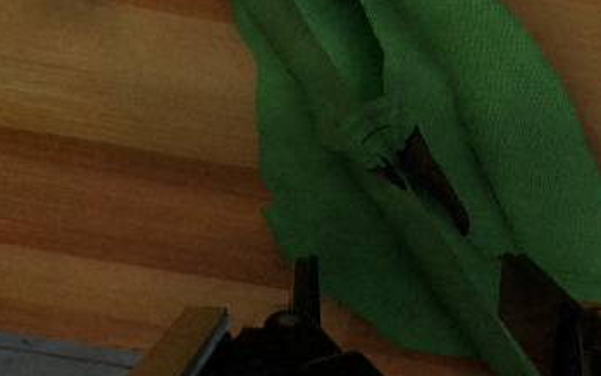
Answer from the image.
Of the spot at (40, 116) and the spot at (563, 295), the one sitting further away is the spot at (40, 116).
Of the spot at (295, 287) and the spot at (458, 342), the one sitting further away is the spot at (458, 342).
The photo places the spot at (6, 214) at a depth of 242 mm.
